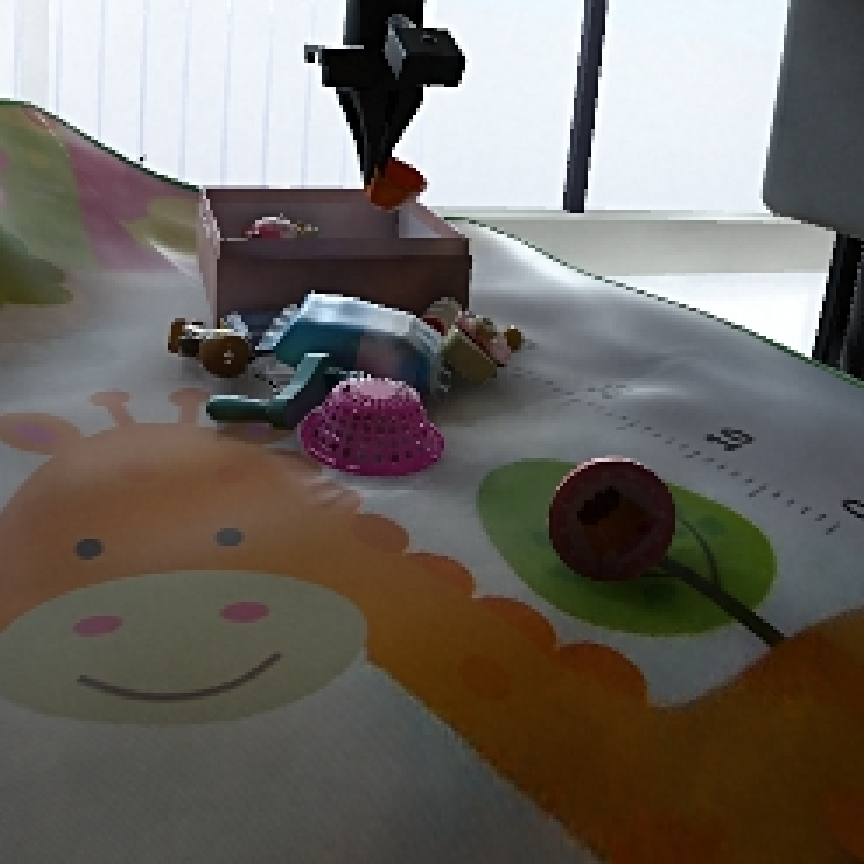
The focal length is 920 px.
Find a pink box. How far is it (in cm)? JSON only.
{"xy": [397, 232], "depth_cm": 89.7}
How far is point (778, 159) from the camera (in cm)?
87.2
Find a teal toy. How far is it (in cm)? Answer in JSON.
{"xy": [306, 383], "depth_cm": 51.6}
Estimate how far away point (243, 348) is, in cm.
57.0
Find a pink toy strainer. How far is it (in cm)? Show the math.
Location: (344, 397)
Opposite edges: (300, 426), (437, 426)
Size in the image = 437 - 300 = 137 px
Real size ≈ 7.7 cm
Depth = focal length * real size / size in the image = 920 * 7.7 / 137 = 51.7 cm
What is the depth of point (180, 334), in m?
0.59
